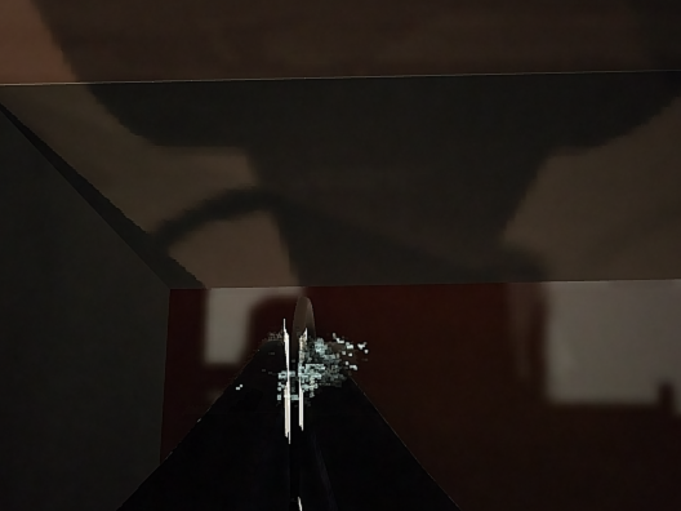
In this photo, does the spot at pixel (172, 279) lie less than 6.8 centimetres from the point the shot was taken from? No
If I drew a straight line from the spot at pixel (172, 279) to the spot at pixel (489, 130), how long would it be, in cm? Around 10.9 centimetres
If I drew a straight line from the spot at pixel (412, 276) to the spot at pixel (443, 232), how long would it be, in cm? Around 3.8 centimetres
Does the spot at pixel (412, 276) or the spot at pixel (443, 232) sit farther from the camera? The spot at pixel (412, 276)
